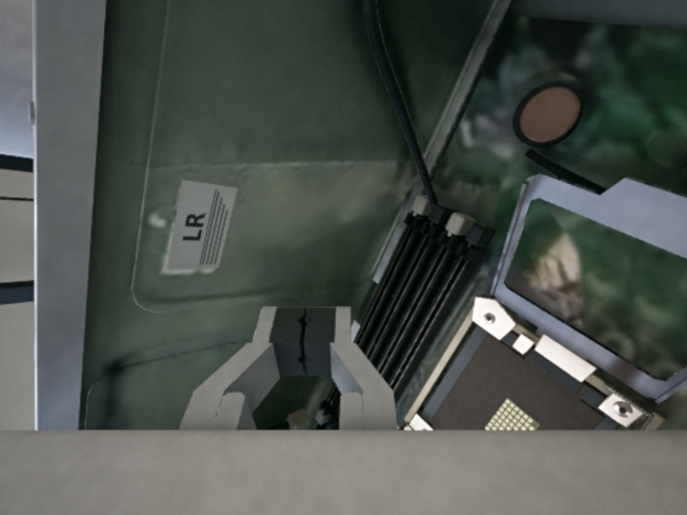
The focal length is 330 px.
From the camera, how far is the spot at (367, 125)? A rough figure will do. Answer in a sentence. The spot at (367, 125) has a depth from the camera of 0.13 meters.
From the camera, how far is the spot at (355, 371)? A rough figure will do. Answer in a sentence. The spot at (355, 371) has a depth from the camera of 0.09 meters.
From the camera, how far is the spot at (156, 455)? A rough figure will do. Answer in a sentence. The spot at (156, 455) has a depth from the camera of 0.07 meters.
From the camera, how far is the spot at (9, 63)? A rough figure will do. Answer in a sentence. The spot at (9, 63) has a depth from the camera of 0.19 meters.
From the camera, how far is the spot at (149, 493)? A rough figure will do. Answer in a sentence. The spot at (149, 493) has a depth from the camera of 0.06 meters.
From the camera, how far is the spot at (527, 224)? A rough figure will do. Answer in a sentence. The spot at (527, 224) has a depth from the camera of 0.14 meters.
